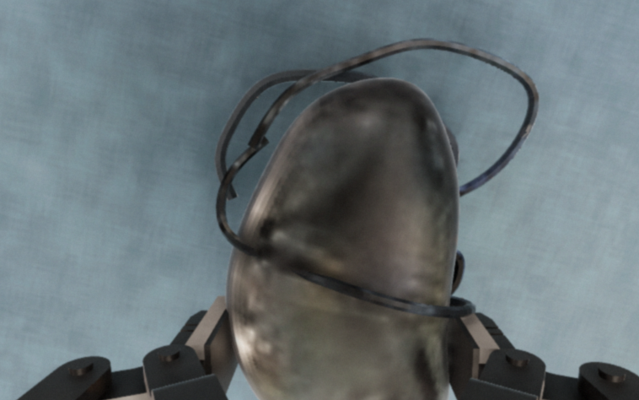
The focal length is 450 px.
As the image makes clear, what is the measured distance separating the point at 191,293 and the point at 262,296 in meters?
0.093

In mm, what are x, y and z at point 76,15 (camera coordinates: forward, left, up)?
(182, 99, 75)

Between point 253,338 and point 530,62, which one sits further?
point 530,62

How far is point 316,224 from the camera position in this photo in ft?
0.377

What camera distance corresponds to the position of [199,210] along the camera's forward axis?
0.644 ft

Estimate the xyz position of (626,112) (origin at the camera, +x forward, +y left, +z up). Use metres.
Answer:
(0.188, -0.128, 0.036)

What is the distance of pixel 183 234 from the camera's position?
198 millimetres

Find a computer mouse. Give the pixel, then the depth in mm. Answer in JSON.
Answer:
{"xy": [329, 293], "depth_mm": 117}

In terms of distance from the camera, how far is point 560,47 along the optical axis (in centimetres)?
18.3

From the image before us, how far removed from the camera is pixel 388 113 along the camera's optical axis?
116 millimetres

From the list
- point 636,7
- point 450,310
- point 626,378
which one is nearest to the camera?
point 626,378

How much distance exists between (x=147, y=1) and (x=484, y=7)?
135mm

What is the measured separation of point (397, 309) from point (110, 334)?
6.02 inches

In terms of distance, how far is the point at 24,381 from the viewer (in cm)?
21.2

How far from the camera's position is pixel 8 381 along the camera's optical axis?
0.694 ft

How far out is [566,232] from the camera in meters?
0.197

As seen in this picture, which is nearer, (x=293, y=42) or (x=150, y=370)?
(x=150, y=370)

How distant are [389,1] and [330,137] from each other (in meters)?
0.094
